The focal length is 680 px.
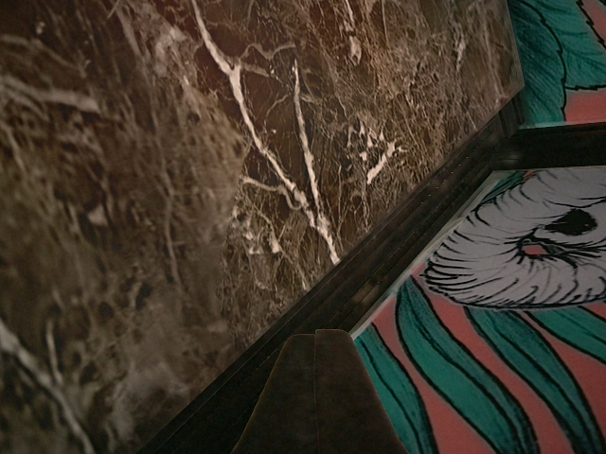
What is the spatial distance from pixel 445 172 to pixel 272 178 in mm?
208

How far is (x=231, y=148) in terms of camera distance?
13.28 inches

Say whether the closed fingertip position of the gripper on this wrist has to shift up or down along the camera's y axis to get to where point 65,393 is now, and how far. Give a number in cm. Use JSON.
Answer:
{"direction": "down", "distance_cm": 4.4}

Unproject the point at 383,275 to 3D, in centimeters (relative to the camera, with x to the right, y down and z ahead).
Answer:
(6.1, 3.7, 52.3)

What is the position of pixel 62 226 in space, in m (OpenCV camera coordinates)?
(-0.095, 0.000, 0.271)

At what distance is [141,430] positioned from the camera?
29.8 centimetres

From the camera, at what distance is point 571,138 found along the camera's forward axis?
0.598 metres

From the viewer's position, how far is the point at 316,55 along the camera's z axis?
1.263 ft

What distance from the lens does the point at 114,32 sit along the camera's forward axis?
0.288 meters

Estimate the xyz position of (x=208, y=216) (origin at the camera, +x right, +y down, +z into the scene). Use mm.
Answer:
(-45, -5, 326)

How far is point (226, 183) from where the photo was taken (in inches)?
13.19

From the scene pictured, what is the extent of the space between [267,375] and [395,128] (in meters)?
0.180

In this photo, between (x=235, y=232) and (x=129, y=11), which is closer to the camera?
(x=129, y=11)

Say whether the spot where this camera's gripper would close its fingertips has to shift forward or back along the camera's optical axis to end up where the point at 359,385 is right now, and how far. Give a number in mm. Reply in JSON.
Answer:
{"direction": "back", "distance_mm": 23}

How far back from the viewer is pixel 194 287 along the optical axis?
0.320 metres

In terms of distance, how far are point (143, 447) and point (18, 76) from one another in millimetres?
170

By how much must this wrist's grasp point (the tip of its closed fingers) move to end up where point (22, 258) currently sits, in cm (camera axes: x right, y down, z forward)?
(-10.7, -1.0, 15.2)

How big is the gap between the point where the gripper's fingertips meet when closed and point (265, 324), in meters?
0.252

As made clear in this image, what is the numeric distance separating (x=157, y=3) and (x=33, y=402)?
0.176 meters

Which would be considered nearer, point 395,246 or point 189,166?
point 189,166

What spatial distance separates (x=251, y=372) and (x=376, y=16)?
230 mm

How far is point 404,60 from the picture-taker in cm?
45.1

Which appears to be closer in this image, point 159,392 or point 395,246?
point 159,392

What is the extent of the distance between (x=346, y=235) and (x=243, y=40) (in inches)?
5.07

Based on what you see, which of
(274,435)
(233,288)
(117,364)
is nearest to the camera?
(274,435)

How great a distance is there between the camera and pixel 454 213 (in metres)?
0.592

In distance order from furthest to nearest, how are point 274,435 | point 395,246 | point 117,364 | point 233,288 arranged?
point 395,246 → point 233,288 → point 117,364 → point 274,435
